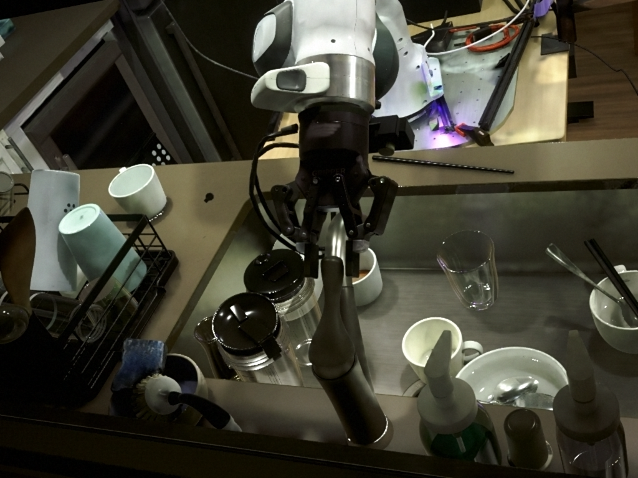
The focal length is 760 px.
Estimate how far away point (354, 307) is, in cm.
84.7
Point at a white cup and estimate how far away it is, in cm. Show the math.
Location: (128, 189)
Edge pixels: (117, 203), (160, 182)
Size in the image = √((160 − 117)² + (203 − 182)²) = 48 px
True size ≈ 8.3 cm
Depth = focal length × true size ÷ size in the image = 760 × 8.3 ÷ 48 = 131.4 cm
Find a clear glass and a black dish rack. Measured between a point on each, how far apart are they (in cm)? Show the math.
Clear glass: pixel (470, 284), depth ≈ 116.2 cm
Black dish rack: pixel (104, 357), depth ≈ 113.2 cm
Offset across the image ≈ 56.1 cm
Depth offset = 116.2 − 113.2 = 3.0 cm
Distance = √(offset across the image² + depth offset²) = √(56.1² + 3.0²) = 56.2 cm
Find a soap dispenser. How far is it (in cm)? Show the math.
Location: (578, 417)
Edge pixels: (552, 409), (618, 401)
Size in the image = √((618 − 552)² + (409 − 401)²) = 66 px
True size ≈ 5.8 cm
Depth = focal length × true size ÷ size in the image = 760 × 5.8 ÷ 66 = 66.8 cm
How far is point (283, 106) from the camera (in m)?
0.809
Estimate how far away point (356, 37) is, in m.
0.794
